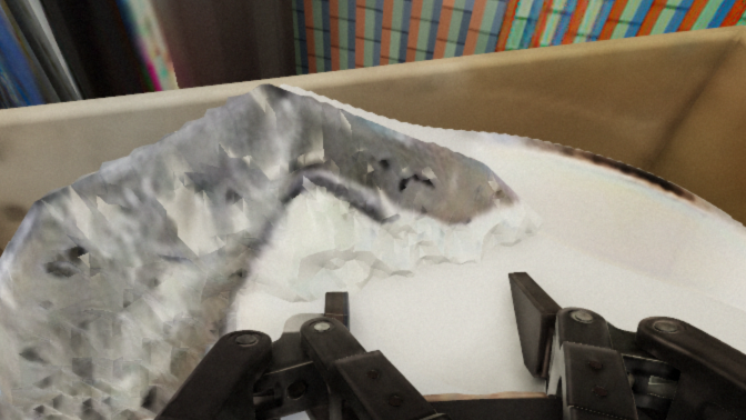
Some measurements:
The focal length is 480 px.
In its own camera frame, must the tool tip rise or drop to point straight at the spot at pixel (699, 66)?
up
left/right + up/down from the gripper axis to the spot at pixel (489, 105)
5 cm to the right, 6 cm up
Should the jaws be shifted right to match up with the spot at pixel (699, 66)? Return a boolean.
true
left or right of the gripper, the spot at pixel (522, 130)?
right
How far forward must the end effector still travel before its fingertips draw even with the spot at pixel (489, 105)?
9 cm
How far up or down in the gripper frame must the TCP shift to be aligned with the spot at pixel (522, 130)?
4 cm up
How far ahead of your fingertips is the spot at pixel (522, 130), counting only the way the gripper faces?
10 cm
